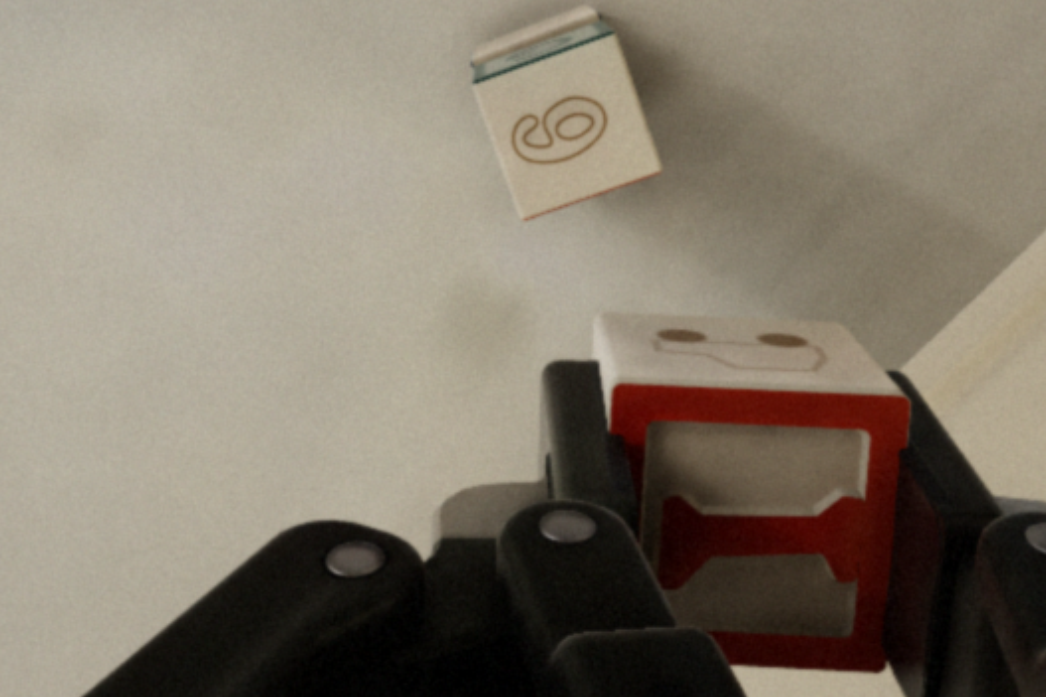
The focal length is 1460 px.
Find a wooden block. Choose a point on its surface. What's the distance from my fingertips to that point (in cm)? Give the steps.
Where the fingertips would meet: at (712, 441), depth ~ 17.2 cm
Wooden block: at (564, 114), depth ~ 28.6 cm
Forward = object depth - fingertip depth = 28.6 - 17.2 = 11.4 cm
Right of the fingertips ~ -0.8 cm
Down from the fingertips ~ -4.6 cm
Distance = sqrt(forward**2 + right**2 + down**2) = sqrt(11.4**2 + (-0.8)**2 + (-4.6)**2) = 12.3 cm
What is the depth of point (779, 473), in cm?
14.9
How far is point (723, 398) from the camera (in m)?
0.15
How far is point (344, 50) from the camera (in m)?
0.34
